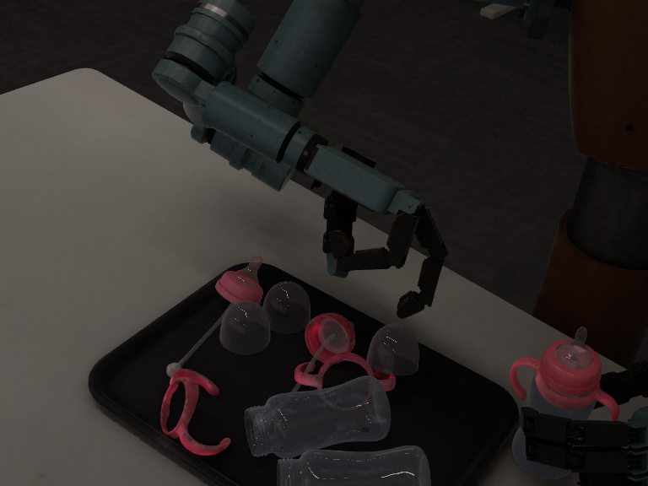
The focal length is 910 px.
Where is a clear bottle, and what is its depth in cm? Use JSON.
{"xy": [325, 411], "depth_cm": 92.5}
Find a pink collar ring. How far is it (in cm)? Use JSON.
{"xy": [556, 364], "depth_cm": 87.9}
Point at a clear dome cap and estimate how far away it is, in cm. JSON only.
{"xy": [244, 338], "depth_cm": 105.4}
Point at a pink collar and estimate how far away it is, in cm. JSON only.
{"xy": [320, 329], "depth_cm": 107.8}
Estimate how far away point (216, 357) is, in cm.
105.9
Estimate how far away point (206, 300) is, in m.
1.13
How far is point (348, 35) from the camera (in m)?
1.12
